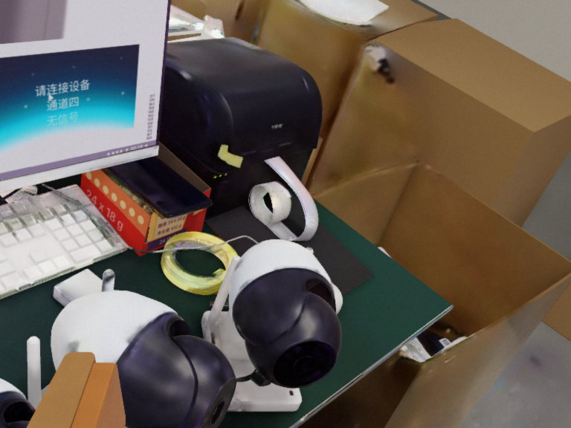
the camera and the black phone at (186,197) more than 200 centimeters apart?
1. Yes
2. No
2
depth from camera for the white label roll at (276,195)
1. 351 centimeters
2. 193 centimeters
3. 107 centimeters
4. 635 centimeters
3
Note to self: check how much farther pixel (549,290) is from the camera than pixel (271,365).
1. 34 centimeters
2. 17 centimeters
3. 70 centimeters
3
